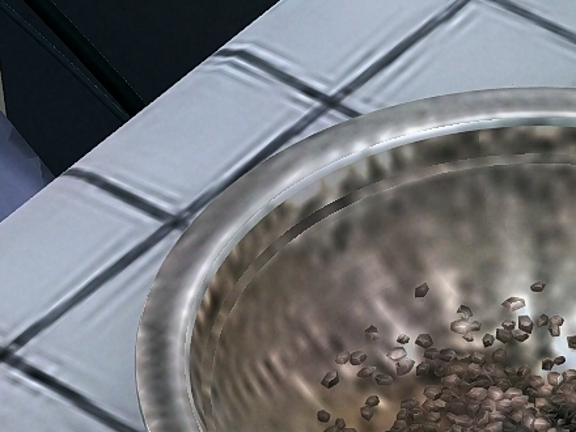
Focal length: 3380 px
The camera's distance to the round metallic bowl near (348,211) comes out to six hundred nine millimetres.
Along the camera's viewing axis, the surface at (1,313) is six hundred forty-two millimetres out.
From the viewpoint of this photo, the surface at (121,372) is six hundred twenty-eight millimetres away.
